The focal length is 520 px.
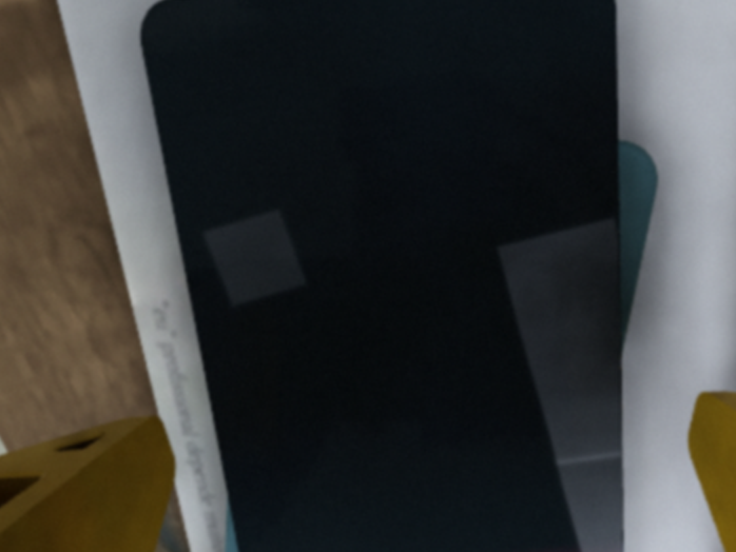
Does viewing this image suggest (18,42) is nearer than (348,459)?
No

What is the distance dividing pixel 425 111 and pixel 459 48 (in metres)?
0.01

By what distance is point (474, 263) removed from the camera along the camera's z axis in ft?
0.31

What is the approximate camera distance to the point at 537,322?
3.79 inches

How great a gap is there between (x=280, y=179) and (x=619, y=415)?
8.0 centimetres

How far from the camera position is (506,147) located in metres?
0.09

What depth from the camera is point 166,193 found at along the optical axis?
0.12 m

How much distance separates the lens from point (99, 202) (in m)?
0.14

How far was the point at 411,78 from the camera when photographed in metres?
0.09

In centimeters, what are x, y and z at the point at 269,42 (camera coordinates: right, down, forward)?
(-1.6, -3.9, 8.9)

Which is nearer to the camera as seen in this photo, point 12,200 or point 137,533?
point 137,533

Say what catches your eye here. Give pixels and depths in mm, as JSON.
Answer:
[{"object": "black screen", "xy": [417, 507], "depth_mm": 108}]

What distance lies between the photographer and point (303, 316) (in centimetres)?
10.0

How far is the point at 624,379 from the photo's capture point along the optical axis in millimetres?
116

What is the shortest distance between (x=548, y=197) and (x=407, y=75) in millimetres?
33

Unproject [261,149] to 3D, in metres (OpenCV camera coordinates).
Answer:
(-0.018, -0.022, 0.093)

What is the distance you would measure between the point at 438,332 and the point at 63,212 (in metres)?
0.10

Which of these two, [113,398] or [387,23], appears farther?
[113,398]
